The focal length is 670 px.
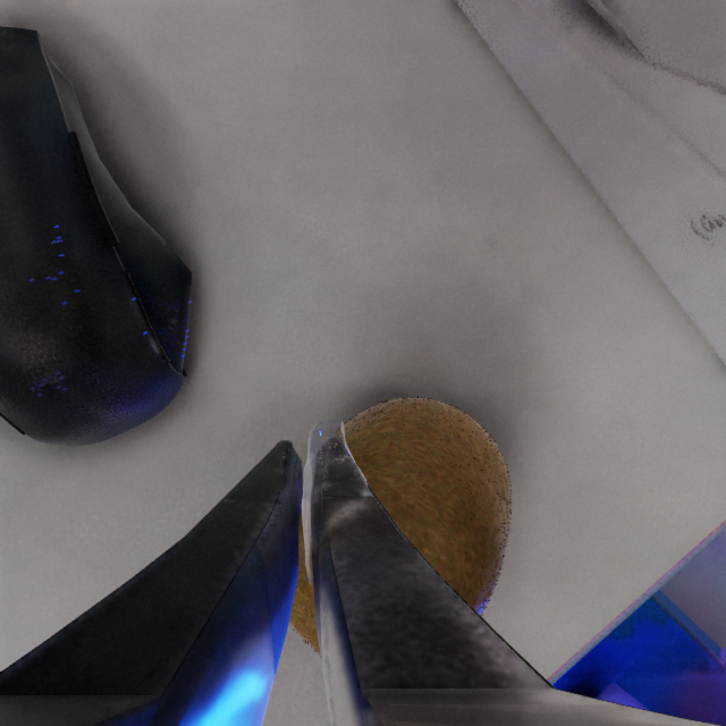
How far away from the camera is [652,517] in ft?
0.641

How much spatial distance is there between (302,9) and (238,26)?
19 mm

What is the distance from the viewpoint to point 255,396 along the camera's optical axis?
19.6 centimetres

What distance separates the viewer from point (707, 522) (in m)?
0.195

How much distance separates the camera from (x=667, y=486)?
195mm

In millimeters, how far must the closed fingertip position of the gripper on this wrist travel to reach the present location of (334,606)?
44

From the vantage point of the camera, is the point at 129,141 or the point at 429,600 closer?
the point at 429,600

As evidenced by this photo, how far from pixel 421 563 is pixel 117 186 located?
0.521ft

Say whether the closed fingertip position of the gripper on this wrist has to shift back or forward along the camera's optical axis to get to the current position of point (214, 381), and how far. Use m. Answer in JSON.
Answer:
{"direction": "forward", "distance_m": 0.085}

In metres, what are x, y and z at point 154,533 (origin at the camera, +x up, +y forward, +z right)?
(-0.050, 0.196, -0.061)

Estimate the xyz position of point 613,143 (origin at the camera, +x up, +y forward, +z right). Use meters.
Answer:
(0.063, 0.193, 0.072)

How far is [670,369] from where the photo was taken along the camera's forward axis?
195 mm

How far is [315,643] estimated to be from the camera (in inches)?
5.55

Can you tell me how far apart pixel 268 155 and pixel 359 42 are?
0.139ft

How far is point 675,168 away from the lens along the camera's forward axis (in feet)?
0.633

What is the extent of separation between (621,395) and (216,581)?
15.4 cm

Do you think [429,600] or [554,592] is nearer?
[429,600]

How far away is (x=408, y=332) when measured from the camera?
19.6 centimetres

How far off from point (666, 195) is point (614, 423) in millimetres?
68

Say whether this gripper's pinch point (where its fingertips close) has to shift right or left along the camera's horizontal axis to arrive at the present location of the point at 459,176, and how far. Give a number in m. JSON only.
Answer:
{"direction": "right", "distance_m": 0.038}

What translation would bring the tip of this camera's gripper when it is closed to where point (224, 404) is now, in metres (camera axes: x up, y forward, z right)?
(0.004, 0.085, -0.031)

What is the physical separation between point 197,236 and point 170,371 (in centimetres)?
4.1

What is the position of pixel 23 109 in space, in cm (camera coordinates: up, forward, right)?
(6.3, 16.6, -8.4)

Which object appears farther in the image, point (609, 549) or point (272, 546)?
point (609, 549)

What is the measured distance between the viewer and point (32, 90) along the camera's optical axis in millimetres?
170
